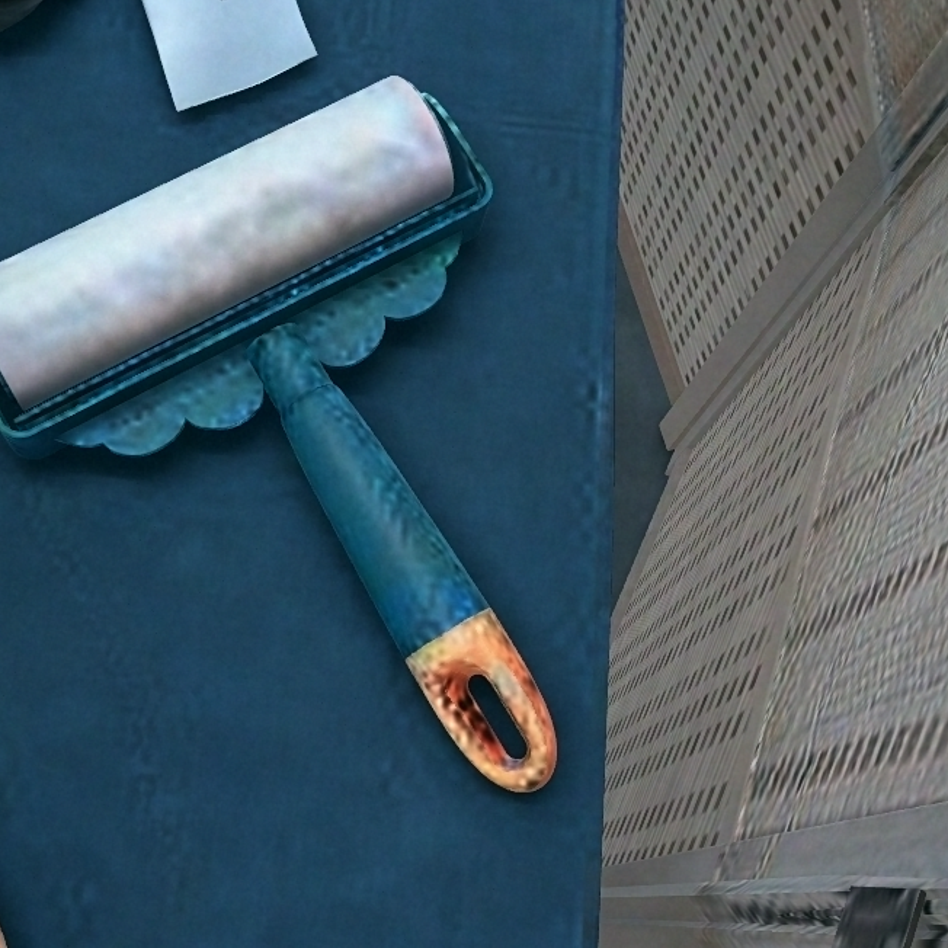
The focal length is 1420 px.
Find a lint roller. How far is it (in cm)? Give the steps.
Position in the image: (396, 175)
Edges: (181, 175), (442, 723)
Size in pixels = √((442 − 181)² + (723 − 175)²) = 607 px
Real size ≈ 18.6 cm
Distance from the camera = focal length × real size ÷ size in pixels = 1420 × 18.6 ÷ 607 = 43.5 cm
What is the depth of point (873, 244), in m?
0.777
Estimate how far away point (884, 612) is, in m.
0.450
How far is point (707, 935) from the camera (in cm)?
46.2
